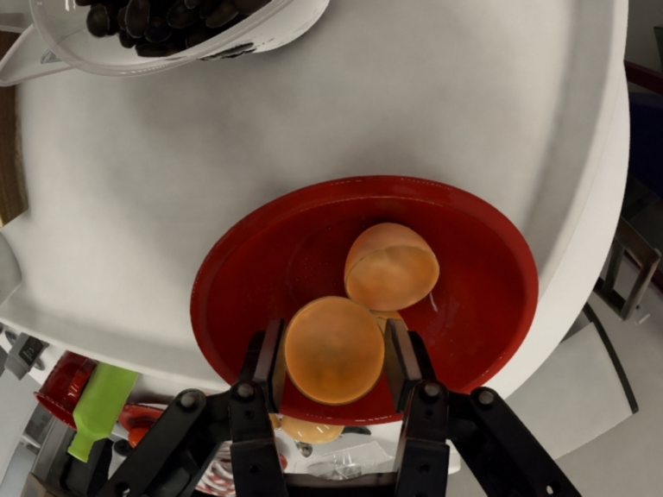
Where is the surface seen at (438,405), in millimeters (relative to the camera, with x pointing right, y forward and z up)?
(34, 81, -49)

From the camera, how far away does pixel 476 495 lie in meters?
0.573

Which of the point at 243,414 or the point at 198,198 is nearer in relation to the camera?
the point at 243,414

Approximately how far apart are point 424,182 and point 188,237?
5.38 inches

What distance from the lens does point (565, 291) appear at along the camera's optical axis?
192mm

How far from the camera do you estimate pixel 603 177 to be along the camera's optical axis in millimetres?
139

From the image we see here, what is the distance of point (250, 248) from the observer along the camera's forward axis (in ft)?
0.429

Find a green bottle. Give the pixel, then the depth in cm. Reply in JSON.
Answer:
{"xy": [112, 393], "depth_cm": 21.5}

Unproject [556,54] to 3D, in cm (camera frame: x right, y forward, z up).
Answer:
(11.6, 10.0, 10.0)

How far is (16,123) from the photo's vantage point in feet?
0.360

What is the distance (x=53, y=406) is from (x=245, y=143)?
1.265 feet

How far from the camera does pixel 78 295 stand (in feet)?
0.637

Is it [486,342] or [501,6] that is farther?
[486,342]

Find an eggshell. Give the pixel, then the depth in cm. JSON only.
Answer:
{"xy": [388, 274], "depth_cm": 15.9}

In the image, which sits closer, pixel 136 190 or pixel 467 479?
pixel 136 190

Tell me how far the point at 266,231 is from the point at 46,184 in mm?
176

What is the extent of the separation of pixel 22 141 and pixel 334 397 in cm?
25.9

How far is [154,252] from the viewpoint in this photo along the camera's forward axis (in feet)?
0.552

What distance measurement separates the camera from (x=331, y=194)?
0.288 ft
